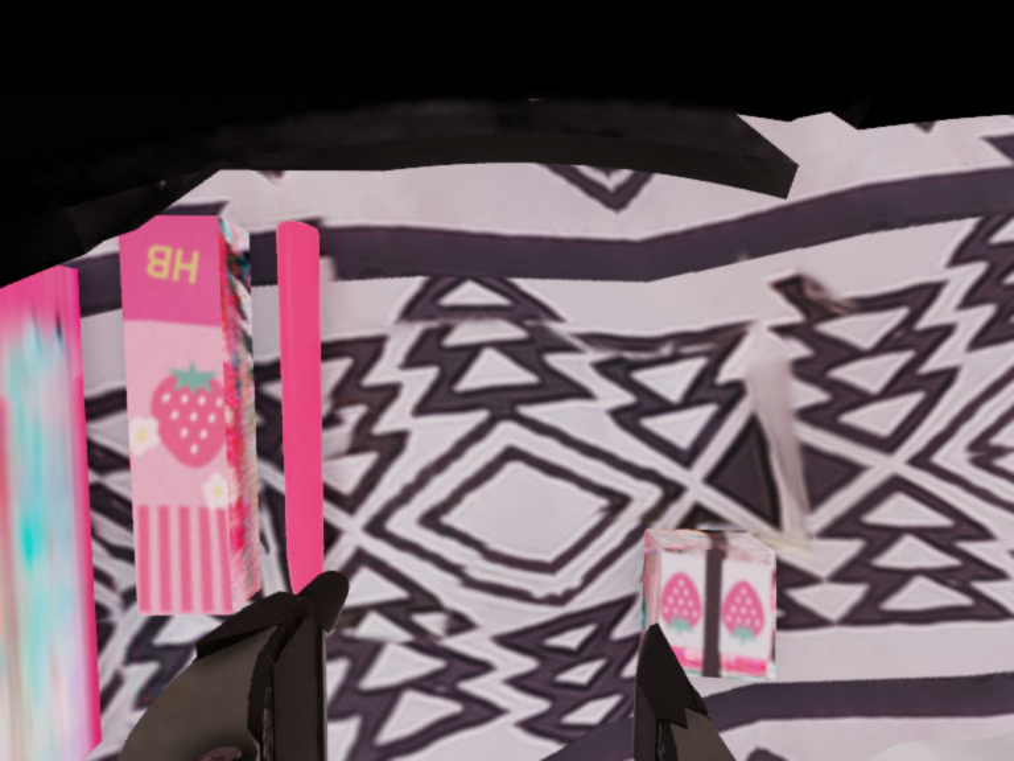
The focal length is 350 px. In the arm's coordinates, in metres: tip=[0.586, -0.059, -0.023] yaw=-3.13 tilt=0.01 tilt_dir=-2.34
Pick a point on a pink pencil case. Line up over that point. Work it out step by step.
Pink pencil case: at (197, 419)
Spot straight below the gripper: (495, 541)
Error right in the picture ≈ -0.125 m
Error up in the picture ≈ 0.062 m
Picture right, in the arm's axes = (cos(yaw), sin(yaw)) = (cos(-3.13), sin(-3.13)) = (-1.000, -0.012)
Picture up, in the arm's axes = (-sin(yaw), cos(yaw)) = (0.012, -1.000)
Move = error right * picture right + error up * picture up = -0.125 * (-1.000, -0.012) + 0.062 * (0.012, -1.000) = (0.126, -0.060) m
Target = tip + move = (0.586, -0.059) + (0.126, -0.060) = (0.712, -0.119) m
Length of the move = sqrt(0.126^2 + (-0.060)^2) = 0.140 m
Already lined up (within 0.02 m)? 0.140 >= 0.02, so no
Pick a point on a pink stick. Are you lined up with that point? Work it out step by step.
Pink stick: at (310, 550)
Spot straight below the gripper: (495, 541)
Error right in the picture ≈ -0.082 m
Error up in the picture ≈ 0.003 m
Picture right, in the arm's axes = (cos(yaw), sin(yaw)) = (cos(-3.13), sin(-3.13)) = (-1.000, -0.012)
Picture up, in the arm's axes = (-sin(yaw), cos(yaw)) = (0.012, -1.000)
Move = error right * picture right + error up * picture up = -0.082 * (-1.000, -0.012) + 0.003 * (0.012, -1.000) = (0.082, -0.002) m
Target = tip + move = (0.586, -0.059) + (0.082, -0.002) = (0.668, -0.061) m
Length of the move = sqrt(0.082^2 + (-0.002)^2) = 0.082 m
Lined up (within 0.02 m)? 0.082 >= 0.02, so no
